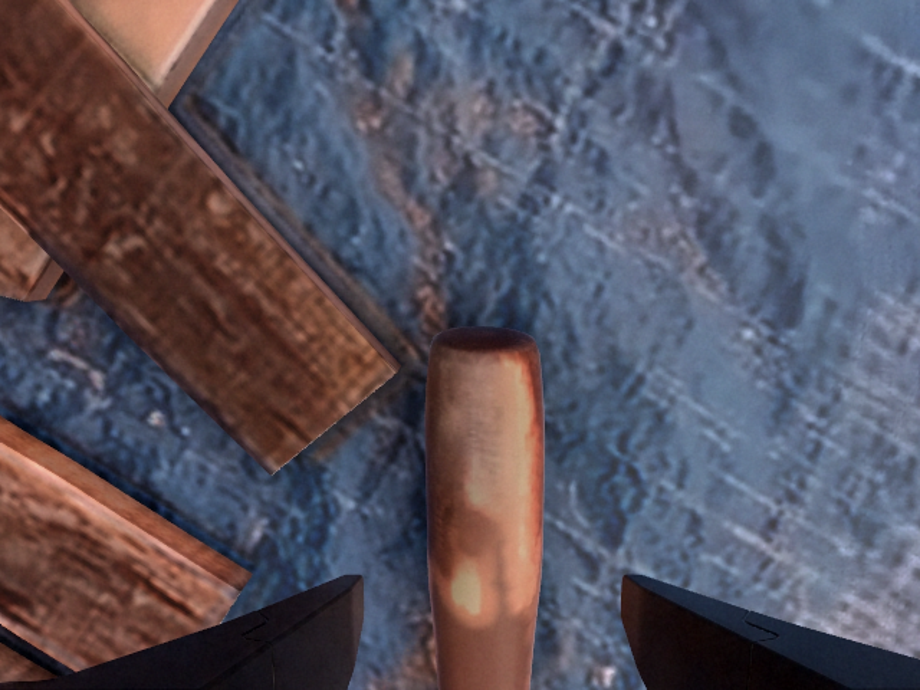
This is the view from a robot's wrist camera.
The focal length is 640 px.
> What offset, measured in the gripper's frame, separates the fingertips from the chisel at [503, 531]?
Right by 0.004 m, up by 0.002 m, forward by 0.024 m.
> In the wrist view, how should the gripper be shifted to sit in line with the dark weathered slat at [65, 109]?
Left by 0.110 m, up by 0.110 m.
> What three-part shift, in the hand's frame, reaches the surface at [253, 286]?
Left by 0.063 m, up by 0.064 m, forward by 0.042 m.
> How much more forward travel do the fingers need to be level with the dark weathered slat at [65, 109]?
0.044 m.
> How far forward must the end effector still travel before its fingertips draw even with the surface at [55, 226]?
0.043 m.
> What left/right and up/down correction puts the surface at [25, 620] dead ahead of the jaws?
Left by 0.142 m, down by 0.040 m.
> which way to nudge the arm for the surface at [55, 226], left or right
Left.
